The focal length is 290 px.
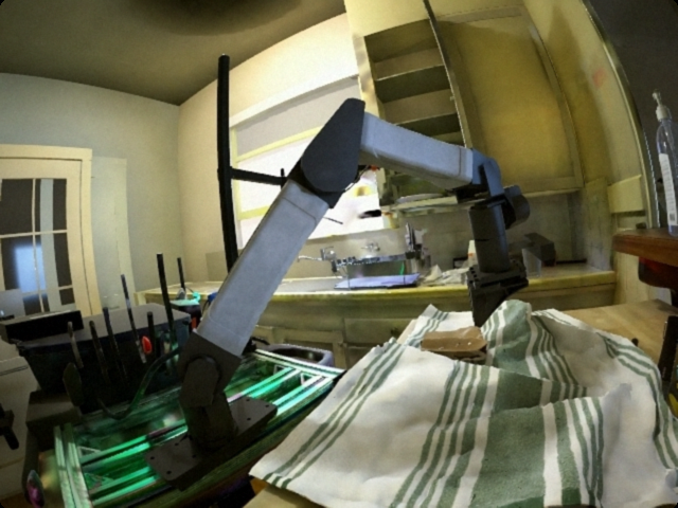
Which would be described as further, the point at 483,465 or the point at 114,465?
the point at 114,465

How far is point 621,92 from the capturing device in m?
0.445

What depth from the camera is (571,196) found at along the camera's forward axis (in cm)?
107.9

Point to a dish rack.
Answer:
(404, 261)

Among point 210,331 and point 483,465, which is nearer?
point 483,465

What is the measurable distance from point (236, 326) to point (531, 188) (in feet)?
3.981

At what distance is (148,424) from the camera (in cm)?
37.2

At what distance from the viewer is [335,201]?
315mm

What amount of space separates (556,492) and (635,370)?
0.255 metres

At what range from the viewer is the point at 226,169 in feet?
2.049

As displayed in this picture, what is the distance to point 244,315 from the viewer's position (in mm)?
294

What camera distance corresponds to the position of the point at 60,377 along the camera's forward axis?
1.071 ft

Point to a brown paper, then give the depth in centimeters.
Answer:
(465,341), 38.6 centimeters

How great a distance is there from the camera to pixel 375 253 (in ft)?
5.480

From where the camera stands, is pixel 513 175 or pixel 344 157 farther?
pixel 513 175

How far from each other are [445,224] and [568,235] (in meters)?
0.689

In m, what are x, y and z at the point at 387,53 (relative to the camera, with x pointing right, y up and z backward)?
(0.289, 1.203, -1.433)

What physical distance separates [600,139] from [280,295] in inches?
58.04

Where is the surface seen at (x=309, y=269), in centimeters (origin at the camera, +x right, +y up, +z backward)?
(-19.0, -10.0, -188.5)
